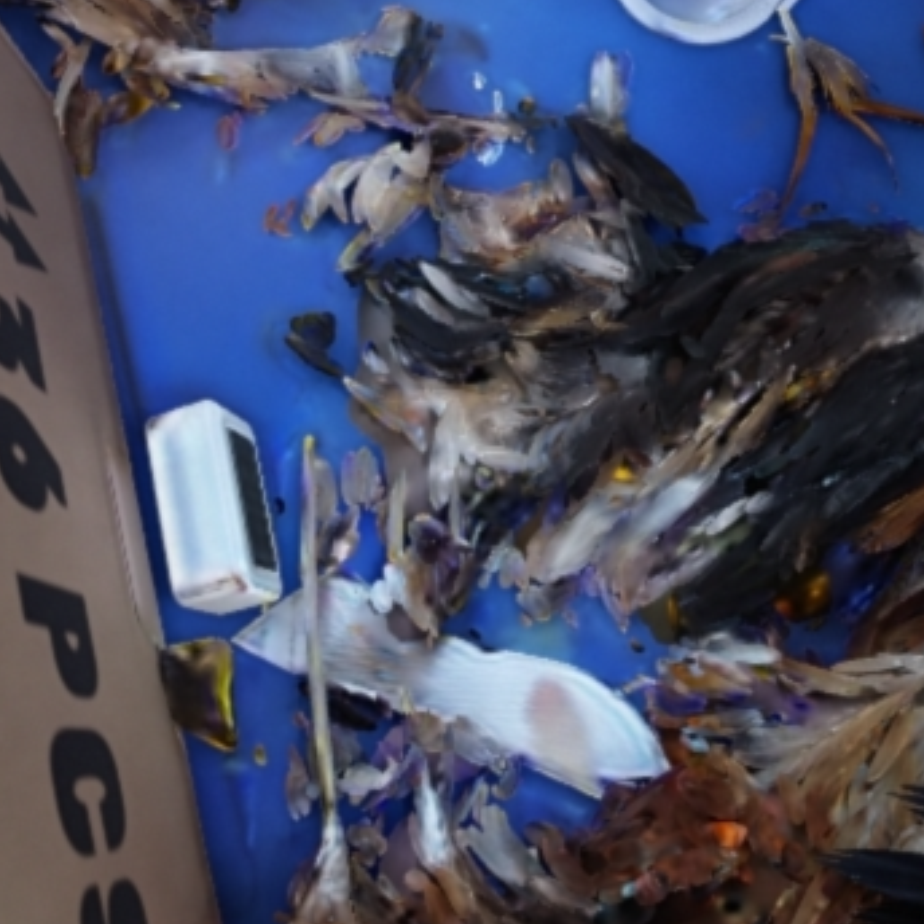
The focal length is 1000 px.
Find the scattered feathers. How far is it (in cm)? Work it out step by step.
Location: (431, 342)
Endpoints: (352, 393), (585, 430)
Apparent size = √((585 − 352)² + (430 − 393)²) = 236 px
True size ≈ 11.2 cm
Distance from the camera = focal length × true size ÷ apparent size = 1000 × 11.2 ÷ 236 = 47.5 cm
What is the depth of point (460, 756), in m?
0.448
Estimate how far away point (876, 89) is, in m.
0.504
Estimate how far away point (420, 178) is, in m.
0.486
